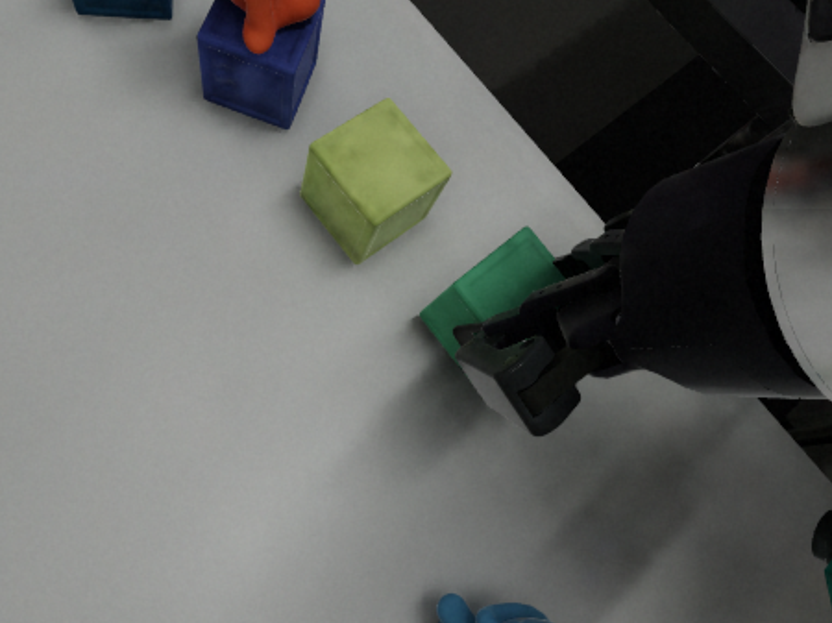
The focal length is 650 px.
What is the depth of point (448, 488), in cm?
34.0
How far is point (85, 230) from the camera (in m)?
0.342
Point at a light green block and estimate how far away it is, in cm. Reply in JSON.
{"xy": [383, 158], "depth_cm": 33.0}
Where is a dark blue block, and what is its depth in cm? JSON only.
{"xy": [263, 89], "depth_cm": 35.6}
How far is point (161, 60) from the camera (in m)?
0.382
